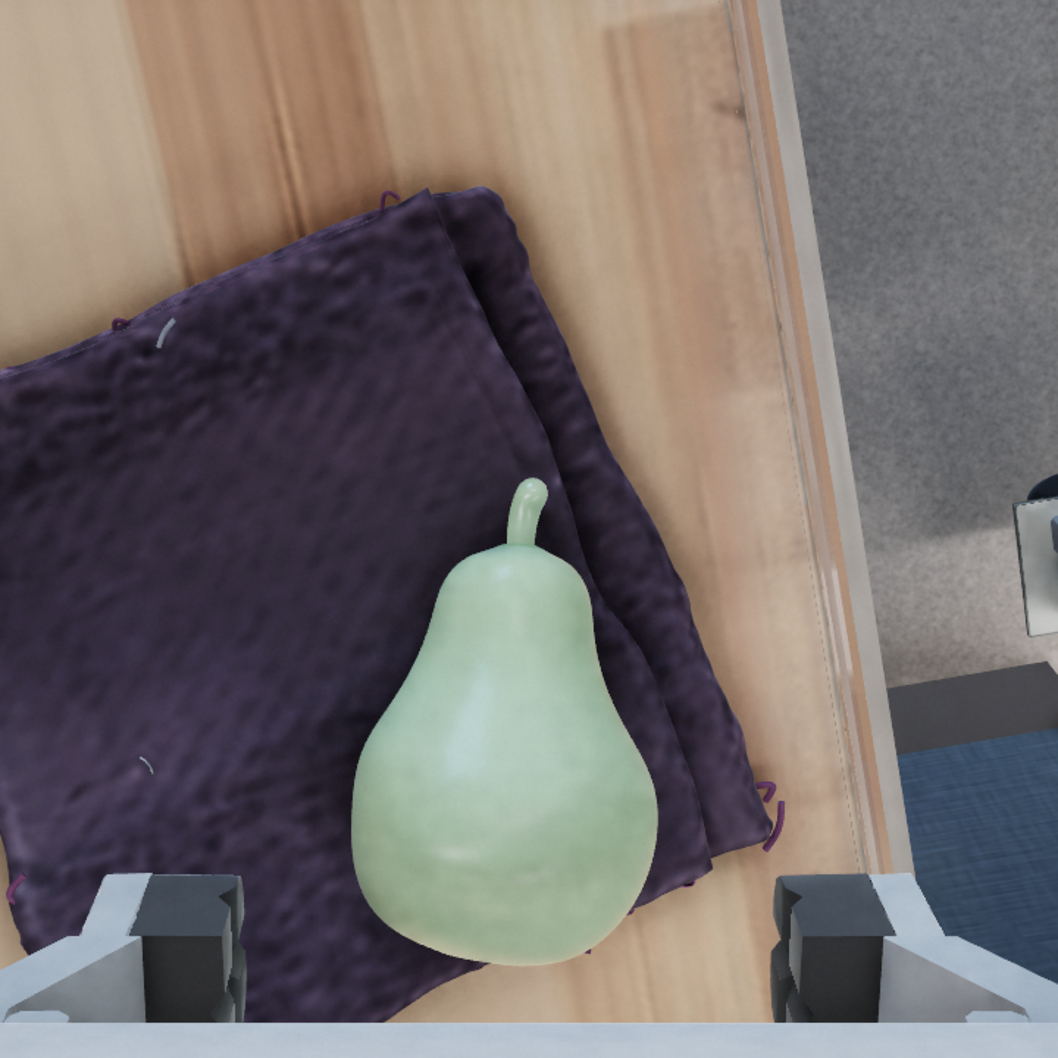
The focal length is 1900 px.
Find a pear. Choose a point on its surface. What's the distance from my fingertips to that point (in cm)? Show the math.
Where the fingertips would meet: at (508, 927), depth ≈ 21.1 cm
Pear: at (532, 764), depth ≈ 22.3 cm
Forward = object depth - fingertip depth = 22.3 - 21.1 = 1.2 cm
Right of the fingertips ≈ 0.3 cm
Down from the fingertips ≈ -1.7 cm
Distance = √(forward² + right² + down²) = √(1.2² + 0.3² + (-1.7)²) = 2.1 cm
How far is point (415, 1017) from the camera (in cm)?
28.6
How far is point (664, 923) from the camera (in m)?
0.281
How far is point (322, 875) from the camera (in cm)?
26.3
